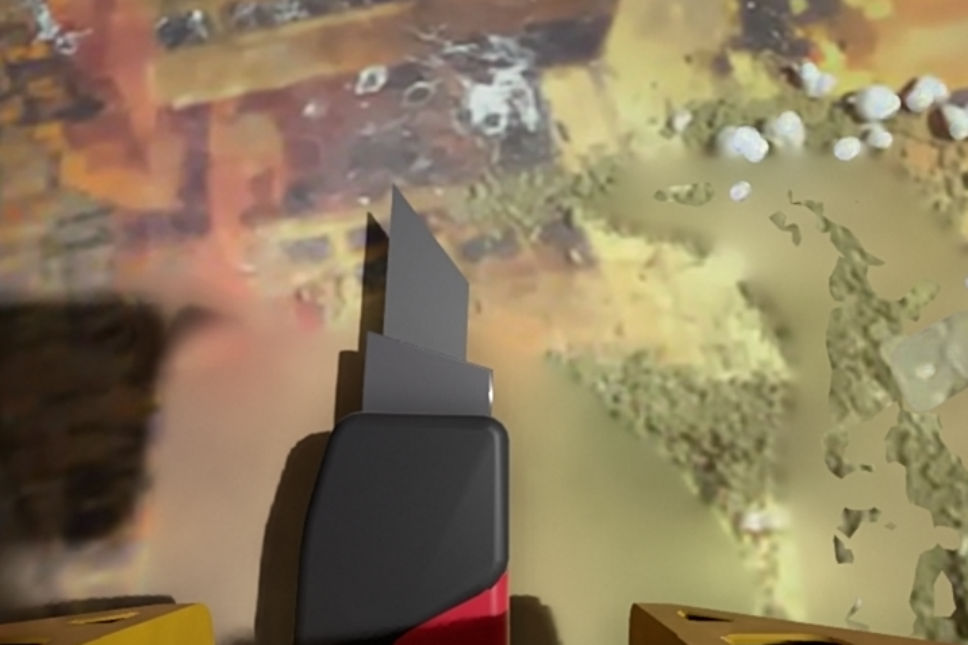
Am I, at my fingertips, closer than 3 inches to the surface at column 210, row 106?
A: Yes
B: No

B: No

